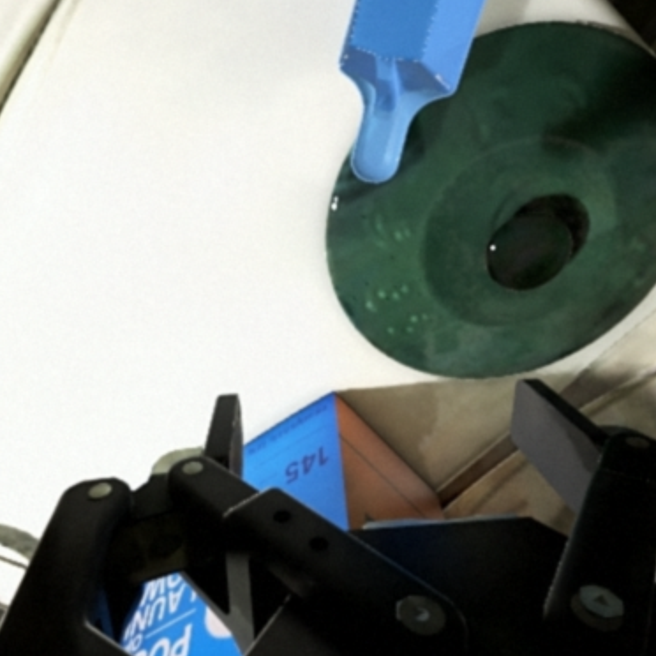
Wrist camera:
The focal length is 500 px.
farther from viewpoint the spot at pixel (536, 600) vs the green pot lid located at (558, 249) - The green pot lid located at (558, 249)
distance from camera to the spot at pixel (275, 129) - 0.298 m
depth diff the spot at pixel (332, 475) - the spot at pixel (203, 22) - 0.074 m
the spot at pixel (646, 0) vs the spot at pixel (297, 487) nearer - The spot at pixel (297, 487)
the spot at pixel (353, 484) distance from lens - 0.340 m
